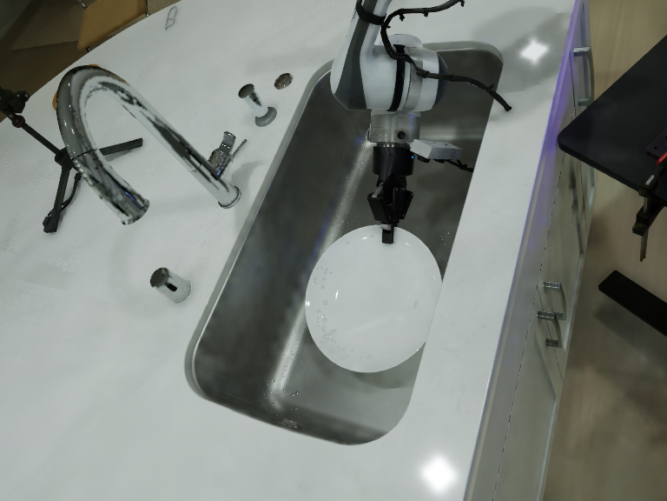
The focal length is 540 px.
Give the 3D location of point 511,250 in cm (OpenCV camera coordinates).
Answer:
(25.0, 0.1, 75.0)

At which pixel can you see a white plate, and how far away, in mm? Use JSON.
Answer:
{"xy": [376, 281], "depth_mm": 990}

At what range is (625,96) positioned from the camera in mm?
957

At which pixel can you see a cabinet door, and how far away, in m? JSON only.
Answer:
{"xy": [536, 437], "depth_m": 1.173}

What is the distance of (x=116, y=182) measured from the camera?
2.314ft

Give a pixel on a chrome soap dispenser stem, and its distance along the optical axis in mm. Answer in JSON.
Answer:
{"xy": [248, 95], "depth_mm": 1064}

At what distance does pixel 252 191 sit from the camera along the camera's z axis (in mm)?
1039

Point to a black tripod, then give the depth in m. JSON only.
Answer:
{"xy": [62, 157], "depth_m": 1.272}

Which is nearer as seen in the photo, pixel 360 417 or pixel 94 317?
pixel 360 417

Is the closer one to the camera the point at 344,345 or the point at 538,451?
the point at 344,345

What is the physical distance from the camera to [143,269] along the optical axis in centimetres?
106.1

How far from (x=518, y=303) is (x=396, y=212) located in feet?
0.89

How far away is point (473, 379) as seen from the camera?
2.245 ft

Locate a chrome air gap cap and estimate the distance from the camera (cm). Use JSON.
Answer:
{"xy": [179, 292], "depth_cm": 95.0}

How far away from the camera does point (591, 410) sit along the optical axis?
144.6 cm

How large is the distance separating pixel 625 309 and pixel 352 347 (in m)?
0.99

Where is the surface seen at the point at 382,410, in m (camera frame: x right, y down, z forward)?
(0.088, 0.287, 0.964)

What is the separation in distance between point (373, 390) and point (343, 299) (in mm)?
177

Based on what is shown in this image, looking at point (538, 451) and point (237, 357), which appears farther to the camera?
point (538, 451)

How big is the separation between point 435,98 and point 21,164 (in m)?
1.23

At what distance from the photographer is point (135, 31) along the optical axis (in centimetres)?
161.7

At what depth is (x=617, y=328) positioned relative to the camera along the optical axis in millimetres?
1520
